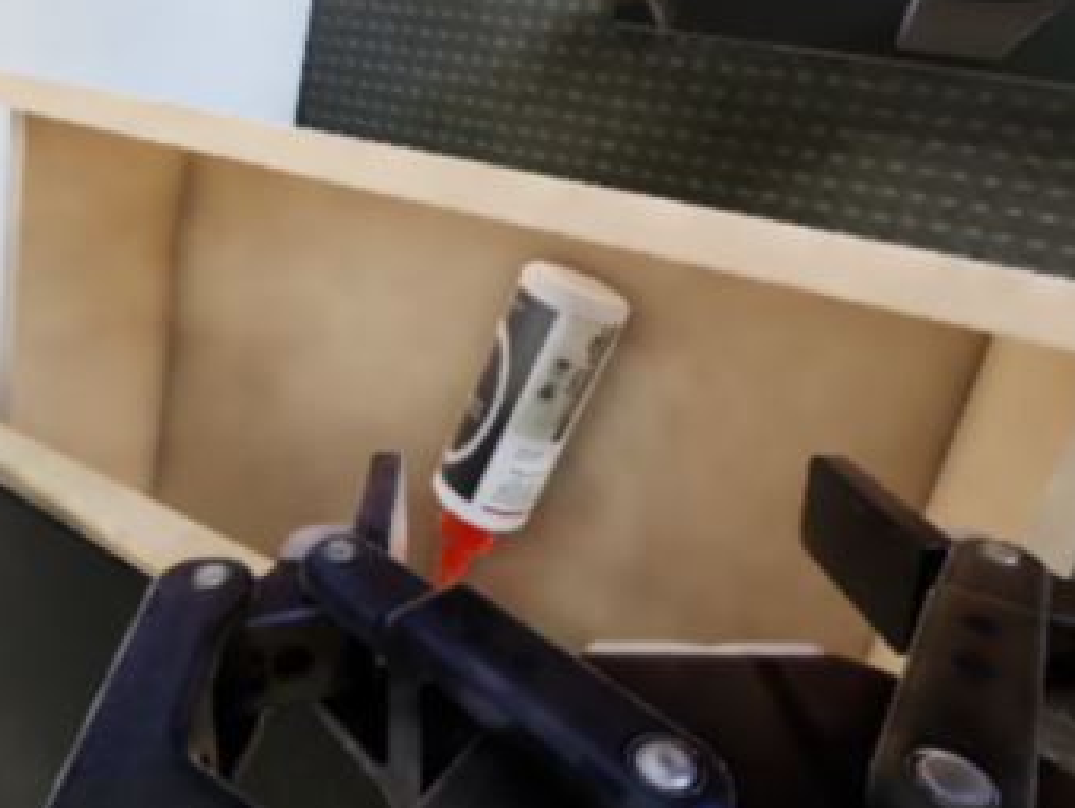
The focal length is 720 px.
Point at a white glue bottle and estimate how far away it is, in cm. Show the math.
Pixel: (497, 469)
Opposite edges: (462, 518), (583, 277)
Span in pixels = √((583 − 462)² + (518 − 277)²) = 270 px
True span ≈ 10.4 cm
Distance from the camera = focal length × true span ÷ span in pixels = 720 × 10.4 ÷ 270 = 27.7 cm
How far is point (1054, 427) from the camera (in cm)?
16.6
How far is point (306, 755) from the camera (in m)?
0.17
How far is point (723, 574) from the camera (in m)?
0.28
